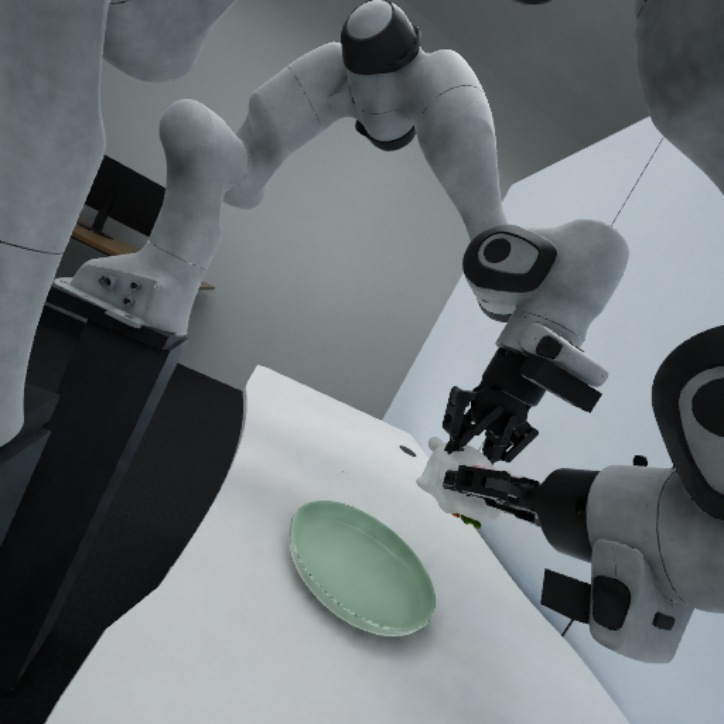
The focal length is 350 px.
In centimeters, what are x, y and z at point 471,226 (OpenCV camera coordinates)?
(18.0, -22.2, 57.7)

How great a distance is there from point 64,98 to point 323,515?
49.5 centimetres

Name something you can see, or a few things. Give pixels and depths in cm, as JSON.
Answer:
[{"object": "green plate", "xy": [366, 552], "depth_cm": 48.7}]

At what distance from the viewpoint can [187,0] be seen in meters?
0.233

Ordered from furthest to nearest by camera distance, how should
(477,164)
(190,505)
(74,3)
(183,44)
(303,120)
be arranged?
(190,505) → (303,120) → (477,164) → (183,44) → (74,3)

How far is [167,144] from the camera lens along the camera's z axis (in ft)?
1.818

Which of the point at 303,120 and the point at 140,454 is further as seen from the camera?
the point at 140,454

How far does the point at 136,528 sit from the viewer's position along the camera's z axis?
127.0cm

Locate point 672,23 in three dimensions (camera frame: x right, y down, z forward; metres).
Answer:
(0.185, -0.202, 0.209)

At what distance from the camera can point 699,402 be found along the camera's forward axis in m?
0.197

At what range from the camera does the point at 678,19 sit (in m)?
0.206

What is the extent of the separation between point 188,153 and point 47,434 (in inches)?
18.25

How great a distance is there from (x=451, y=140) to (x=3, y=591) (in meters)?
1.149

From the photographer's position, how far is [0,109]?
0.173 m

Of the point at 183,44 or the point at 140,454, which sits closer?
the point at 183,44

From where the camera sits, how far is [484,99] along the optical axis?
0.500 metres

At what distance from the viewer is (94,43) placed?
0.600 ft

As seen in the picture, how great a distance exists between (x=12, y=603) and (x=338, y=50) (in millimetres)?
1204
